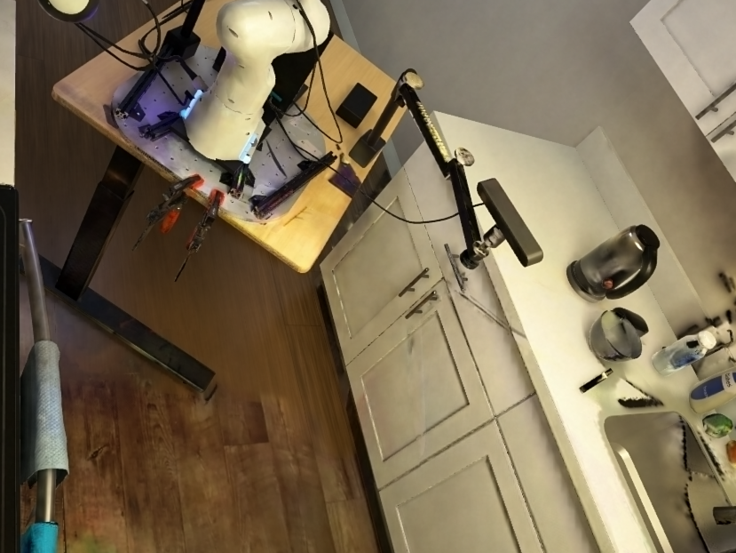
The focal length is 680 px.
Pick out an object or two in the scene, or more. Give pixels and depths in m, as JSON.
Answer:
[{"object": "kettle", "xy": [616, 260], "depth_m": 1.768}, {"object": "cabinet door", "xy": [367, 267], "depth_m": 2.295}, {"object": "dish soap bottle", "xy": [701, 392], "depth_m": 1.831}, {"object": "grey bowl", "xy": [607, 336], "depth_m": 1.795}]

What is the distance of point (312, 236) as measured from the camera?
1.604m

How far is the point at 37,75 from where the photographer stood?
98.03 inches

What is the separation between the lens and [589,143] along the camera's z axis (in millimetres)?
2309

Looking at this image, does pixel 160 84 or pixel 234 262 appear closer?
pixel 160 84

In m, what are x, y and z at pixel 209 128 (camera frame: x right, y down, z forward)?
(-0.342, -0.319, 1.461)

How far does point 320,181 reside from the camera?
1720 mm

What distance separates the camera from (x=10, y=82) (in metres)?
1.261

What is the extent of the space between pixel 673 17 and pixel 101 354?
1.849m

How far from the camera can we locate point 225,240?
8.301 ft

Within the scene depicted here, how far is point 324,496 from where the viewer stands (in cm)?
217.6

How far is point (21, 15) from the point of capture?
260.6cm

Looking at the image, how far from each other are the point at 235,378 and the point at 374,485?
0.570m

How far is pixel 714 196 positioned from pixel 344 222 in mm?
1460

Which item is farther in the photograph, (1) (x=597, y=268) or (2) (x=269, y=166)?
(1) (x=597, y=268)

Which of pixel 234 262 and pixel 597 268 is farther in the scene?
pixel 234 262

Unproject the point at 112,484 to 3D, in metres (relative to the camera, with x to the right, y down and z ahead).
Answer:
(-0.694, 0.564, 1.864)

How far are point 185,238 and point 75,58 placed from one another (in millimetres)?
884
